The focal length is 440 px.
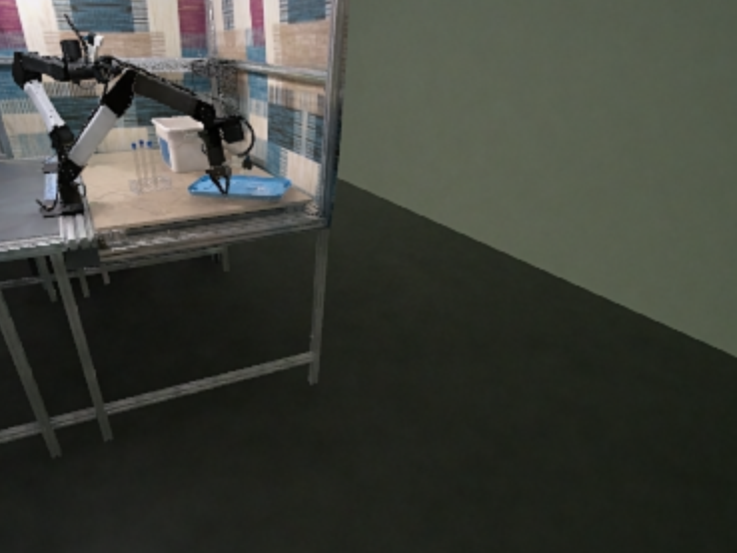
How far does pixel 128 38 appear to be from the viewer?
197.0 cm

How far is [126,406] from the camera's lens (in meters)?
1.343

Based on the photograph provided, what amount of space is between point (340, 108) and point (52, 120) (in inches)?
47.71

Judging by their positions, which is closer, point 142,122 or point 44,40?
point 44,40

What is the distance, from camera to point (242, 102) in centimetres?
204.7

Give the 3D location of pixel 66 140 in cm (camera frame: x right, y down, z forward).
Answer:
(-123.9, -57.5, 166.0)

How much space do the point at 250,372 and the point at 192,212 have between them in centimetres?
63.0

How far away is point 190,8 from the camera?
2085 mm

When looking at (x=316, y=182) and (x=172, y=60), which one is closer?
(x=316, y=182)

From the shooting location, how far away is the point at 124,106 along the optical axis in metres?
1.204

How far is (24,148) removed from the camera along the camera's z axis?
185.1 cm

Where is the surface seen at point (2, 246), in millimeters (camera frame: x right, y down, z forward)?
(-943, -91, 975)

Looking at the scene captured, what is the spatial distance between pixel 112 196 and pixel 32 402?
0.736 m

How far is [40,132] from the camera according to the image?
1871mm

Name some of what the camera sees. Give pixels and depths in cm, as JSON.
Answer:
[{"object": "blue bin lid", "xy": [256, 184], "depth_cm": 161.2}]

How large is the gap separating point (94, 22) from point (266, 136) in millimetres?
944

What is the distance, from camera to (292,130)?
167.6 centimetres

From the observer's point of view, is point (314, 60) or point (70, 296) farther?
point (314, 60)
